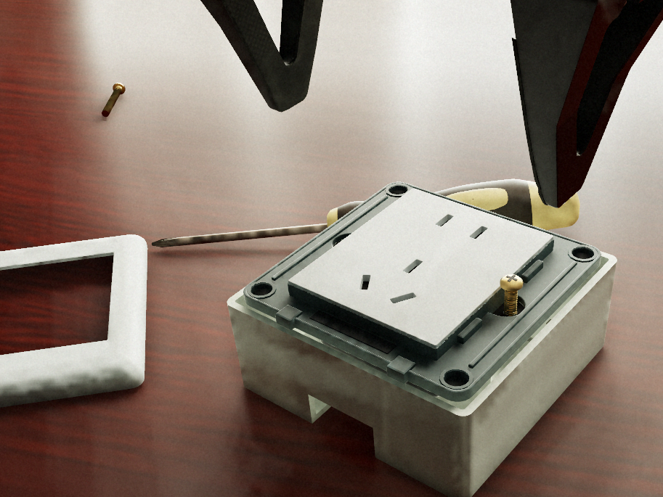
Prompt: I want to know how far the brass screw at 507,281 is from the camera. [meters]
Response: 0.284

Prompt: Which is nearer to the camera, would you say: the surface at 57,101 or the surface at 413,202?
Response: surface at 413,202

Prompt: How far from the camera would you say the surface at 175,344 is? [meters]
Response: 0.346

Prompt: What distance separates the surface at 208,480 from the camera? [meters]
Response: 0.292

